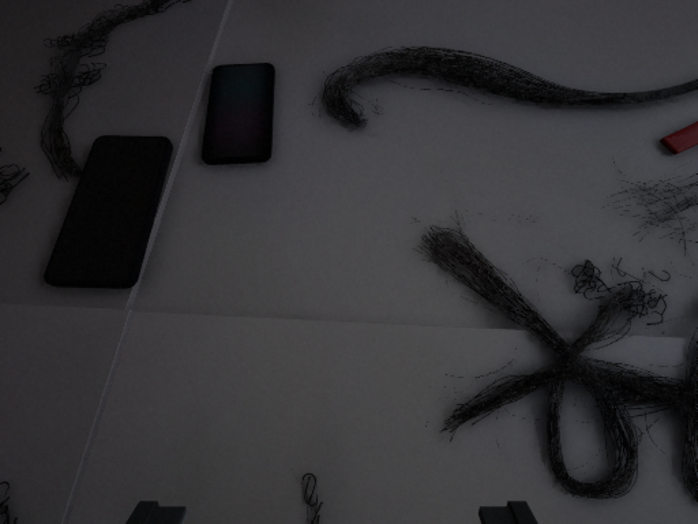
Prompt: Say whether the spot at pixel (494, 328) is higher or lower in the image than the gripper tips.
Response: higher

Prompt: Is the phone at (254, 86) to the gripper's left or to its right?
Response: left

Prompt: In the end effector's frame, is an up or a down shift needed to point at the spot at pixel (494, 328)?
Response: down

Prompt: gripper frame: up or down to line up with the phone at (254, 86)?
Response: up

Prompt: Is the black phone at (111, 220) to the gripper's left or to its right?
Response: left

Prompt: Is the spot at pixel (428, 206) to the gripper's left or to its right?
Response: right

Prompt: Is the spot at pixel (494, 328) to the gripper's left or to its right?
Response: right

